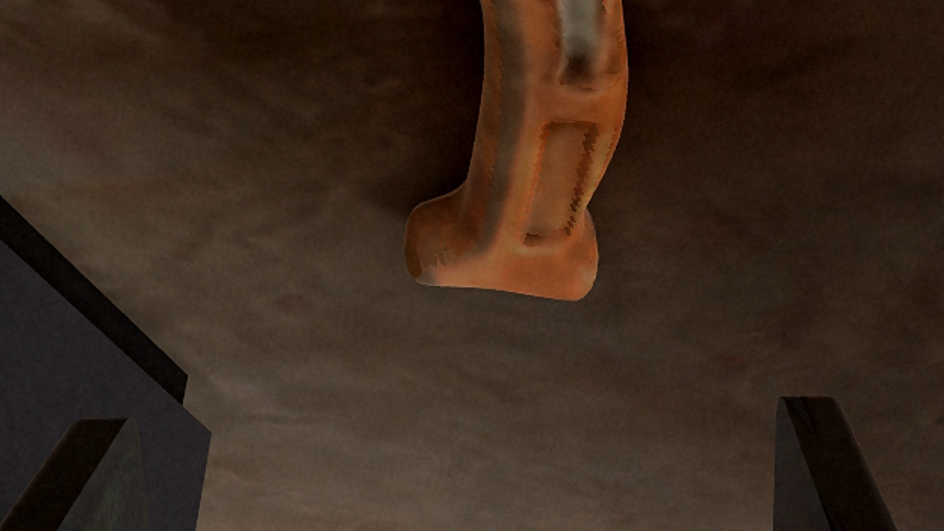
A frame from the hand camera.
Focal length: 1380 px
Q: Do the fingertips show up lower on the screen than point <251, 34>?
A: yes
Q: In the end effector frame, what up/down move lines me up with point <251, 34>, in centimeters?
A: up 2.1 centimeters
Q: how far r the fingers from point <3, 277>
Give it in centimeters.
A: 20.6 centimeters
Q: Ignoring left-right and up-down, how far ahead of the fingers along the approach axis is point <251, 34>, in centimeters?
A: 15.0 centimeters
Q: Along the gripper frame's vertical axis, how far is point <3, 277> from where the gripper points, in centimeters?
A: down 4.1 centimeters
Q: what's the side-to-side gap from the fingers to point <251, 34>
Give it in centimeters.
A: left 5.5 centimeters
